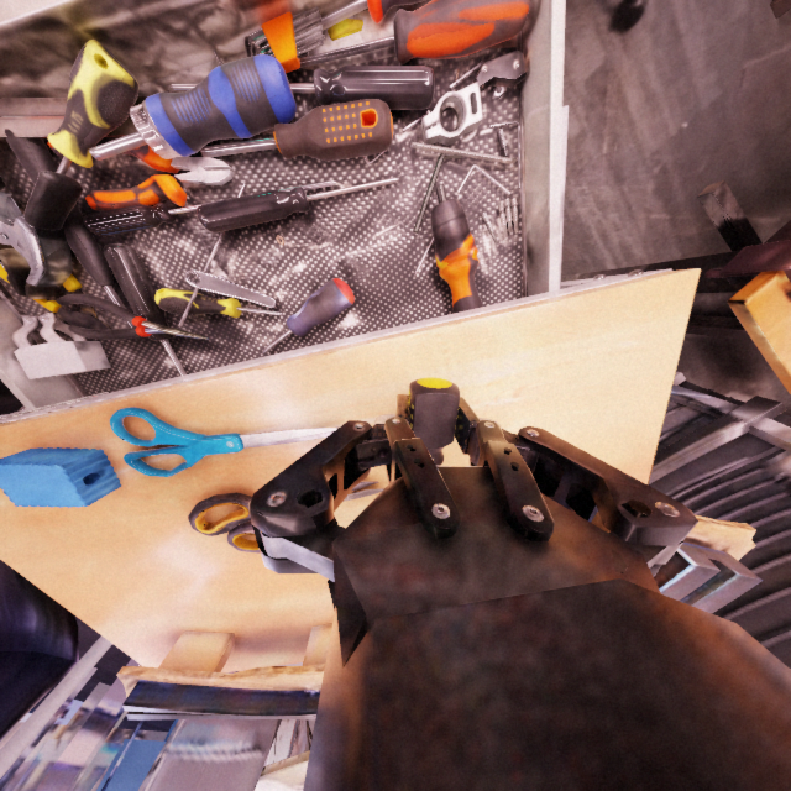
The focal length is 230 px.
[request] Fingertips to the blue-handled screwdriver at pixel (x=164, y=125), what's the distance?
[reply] Roughly 31.3 cm.
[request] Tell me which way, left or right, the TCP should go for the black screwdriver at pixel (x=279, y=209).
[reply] Left.
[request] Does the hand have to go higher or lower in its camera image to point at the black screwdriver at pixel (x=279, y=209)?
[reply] Up.
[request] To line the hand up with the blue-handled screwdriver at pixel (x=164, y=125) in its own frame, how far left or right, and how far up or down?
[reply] Left 21.0 cm, up 20.4 cm.
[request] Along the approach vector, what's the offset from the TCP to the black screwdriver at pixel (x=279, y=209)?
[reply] Roughly 12.9 cm.
